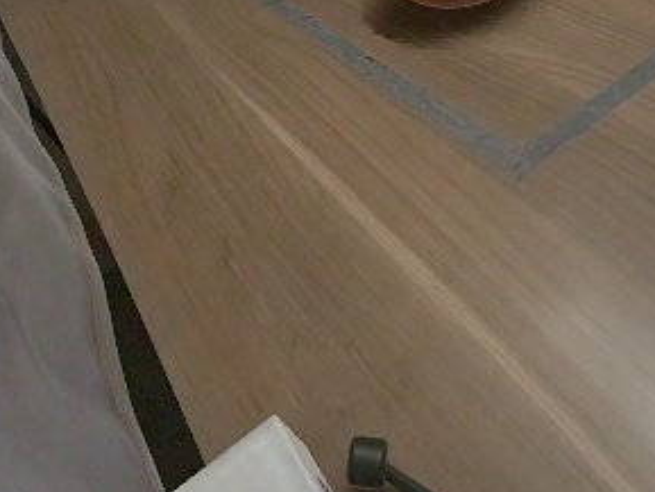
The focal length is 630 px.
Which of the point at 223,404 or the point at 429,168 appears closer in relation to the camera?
the point at 223,404

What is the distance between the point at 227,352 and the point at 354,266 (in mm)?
92

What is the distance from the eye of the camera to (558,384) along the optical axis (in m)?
0.308

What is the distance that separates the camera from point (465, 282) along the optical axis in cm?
36.1

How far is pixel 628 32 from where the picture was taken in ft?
1.438

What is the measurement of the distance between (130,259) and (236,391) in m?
0.153

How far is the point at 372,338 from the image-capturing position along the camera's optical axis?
360mm

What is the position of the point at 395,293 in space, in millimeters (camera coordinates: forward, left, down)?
(373, -41, 27)

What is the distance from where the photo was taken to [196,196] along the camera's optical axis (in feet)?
1.608

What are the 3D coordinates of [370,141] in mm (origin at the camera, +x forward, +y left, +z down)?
(461, -32, -77)

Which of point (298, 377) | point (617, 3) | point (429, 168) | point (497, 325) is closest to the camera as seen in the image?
point (497, 325)

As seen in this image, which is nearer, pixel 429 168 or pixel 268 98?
pixel 429 168

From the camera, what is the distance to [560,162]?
0.389 meters

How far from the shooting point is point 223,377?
38.0 cm

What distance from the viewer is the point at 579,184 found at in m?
0.373

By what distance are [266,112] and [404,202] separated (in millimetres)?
174

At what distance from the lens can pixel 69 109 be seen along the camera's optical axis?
25.16 inches

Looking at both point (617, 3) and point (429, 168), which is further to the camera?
point (617, 3)

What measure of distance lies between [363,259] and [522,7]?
0.268 metres

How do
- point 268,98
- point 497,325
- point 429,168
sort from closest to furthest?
point 497,325 → point 429,168 → point 268,98

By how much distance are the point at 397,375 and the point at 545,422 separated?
7.9cm

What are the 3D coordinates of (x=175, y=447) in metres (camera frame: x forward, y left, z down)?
(1.387, 0.312, 0.416)

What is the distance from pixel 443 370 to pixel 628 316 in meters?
0.099
